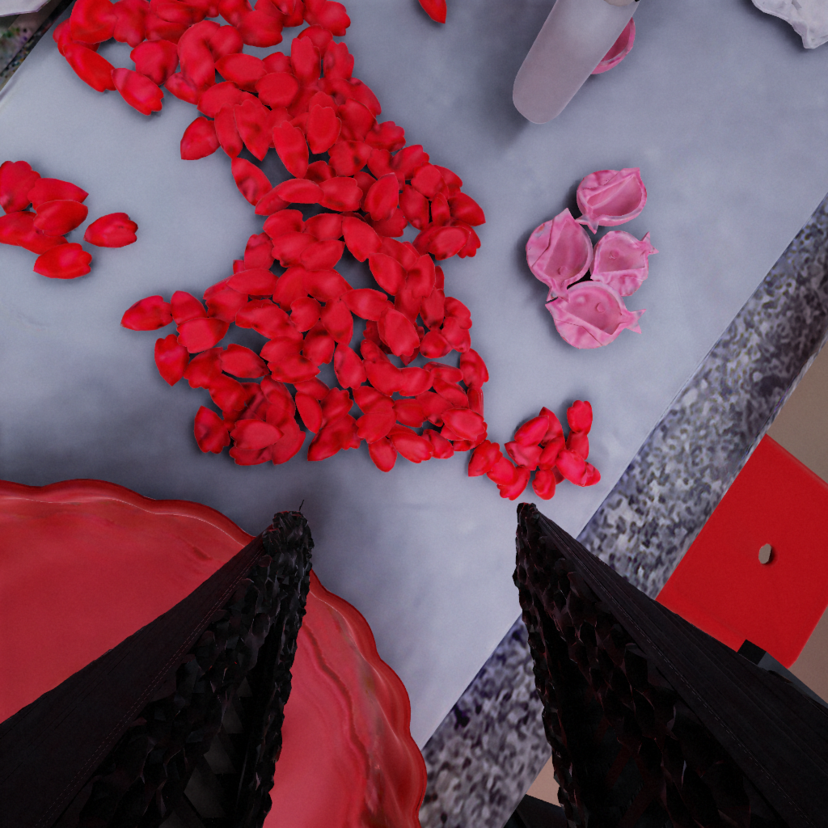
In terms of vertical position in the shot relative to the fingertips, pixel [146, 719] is further down.
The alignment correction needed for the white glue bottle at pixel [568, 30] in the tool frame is 52 millimeters right and 111 millimeters up.
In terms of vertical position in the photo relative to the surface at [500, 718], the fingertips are further up.
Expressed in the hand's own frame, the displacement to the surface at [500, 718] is 46 millimeters right, 170 millimeters down and 33 millimeters forward.
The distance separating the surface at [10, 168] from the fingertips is 202 millimeters.
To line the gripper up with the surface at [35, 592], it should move 149 millimeters left and 72 millimeters down.
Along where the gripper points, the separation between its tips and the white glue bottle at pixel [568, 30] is 108 millimeters.
